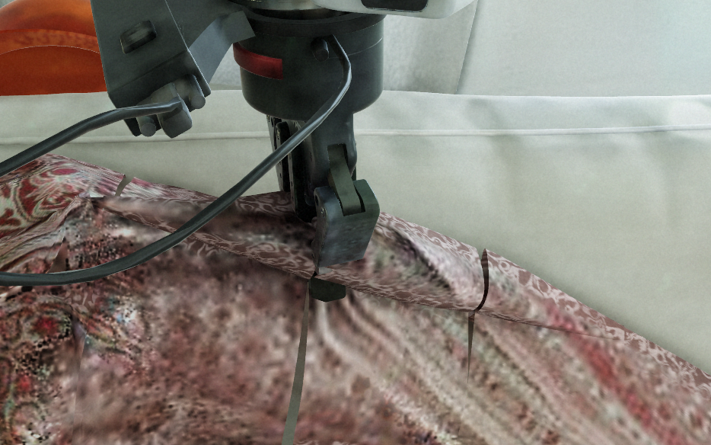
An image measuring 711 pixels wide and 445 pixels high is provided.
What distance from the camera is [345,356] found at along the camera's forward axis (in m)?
0.462

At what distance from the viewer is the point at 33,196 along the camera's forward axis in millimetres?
445

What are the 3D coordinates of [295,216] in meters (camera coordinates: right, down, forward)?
(-0.033, -0.004, 0.415)

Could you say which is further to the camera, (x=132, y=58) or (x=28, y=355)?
(x=28, y=355)

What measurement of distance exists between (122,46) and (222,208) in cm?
11.0

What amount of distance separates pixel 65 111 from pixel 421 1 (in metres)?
0.335

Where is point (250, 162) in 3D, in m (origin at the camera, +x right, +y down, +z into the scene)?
(-0.074, -0.042, 0.535)

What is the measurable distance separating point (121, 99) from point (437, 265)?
0.236 meters

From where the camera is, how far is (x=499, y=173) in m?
0.543

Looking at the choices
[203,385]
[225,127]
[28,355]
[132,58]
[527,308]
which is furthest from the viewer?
[225,127]

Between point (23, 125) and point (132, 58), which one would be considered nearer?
point (132, 58)

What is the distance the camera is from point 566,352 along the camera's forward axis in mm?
522

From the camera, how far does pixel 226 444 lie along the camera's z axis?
446mm

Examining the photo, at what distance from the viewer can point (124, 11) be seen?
0.345 m

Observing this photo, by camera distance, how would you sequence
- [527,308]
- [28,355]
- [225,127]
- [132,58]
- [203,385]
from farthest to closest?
[225,127] > [527,308] > [203,385] > [28,355] > [132,58]

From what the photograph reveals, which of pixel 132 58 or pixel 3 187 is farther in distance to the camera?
pixel 3 187

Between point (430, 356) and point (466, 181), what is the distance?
128 millimetres

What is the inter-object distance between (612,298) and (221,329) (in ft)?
0.938

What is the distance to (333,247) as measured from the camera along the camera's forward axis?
389 millimetres

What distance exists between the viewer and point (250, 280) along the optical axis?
17.07 inches

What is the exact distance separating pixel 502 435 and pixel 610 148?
0.726ft

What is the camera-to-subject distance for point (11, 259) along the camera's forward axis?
372 mm

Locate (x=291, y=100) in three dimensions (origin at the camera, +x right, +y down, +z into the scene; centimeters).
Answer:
(-3.1, -5.8, 36.2)
